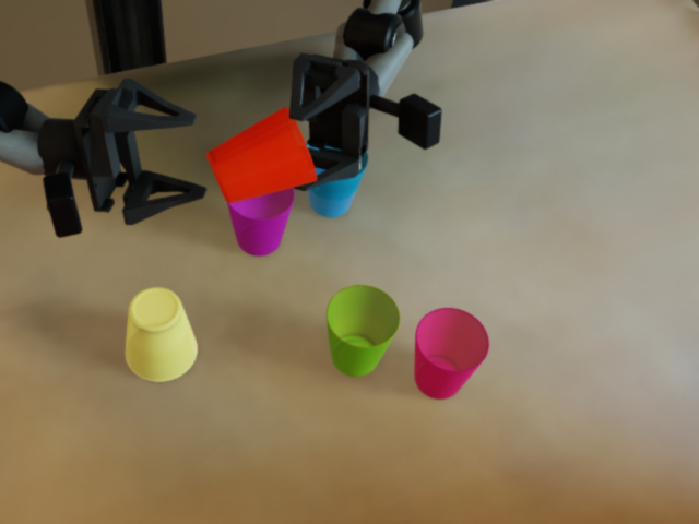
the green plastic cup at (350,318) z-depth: 0.979 m
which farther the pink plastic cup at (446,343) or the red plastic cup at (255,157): the pink plastic cup
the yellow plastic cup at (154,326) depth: 0.886 m
